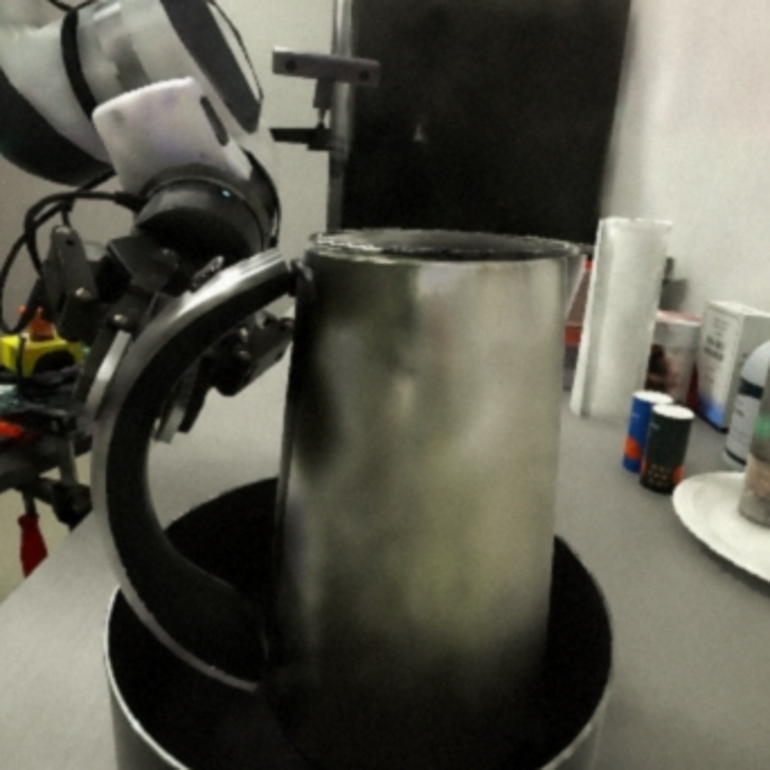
Does a 20 cm opening suffice to grasp the white paper towel roll located at 615,311 across its width? True or false?

True

How far is the metal kettle located at 413,503 from me, looking through this camera (centimeters)?

21.8 cm

From the image, estimate how long the white paper towel roll located at 615,311 really is. Report lengths in centimeters.

27.9 cm

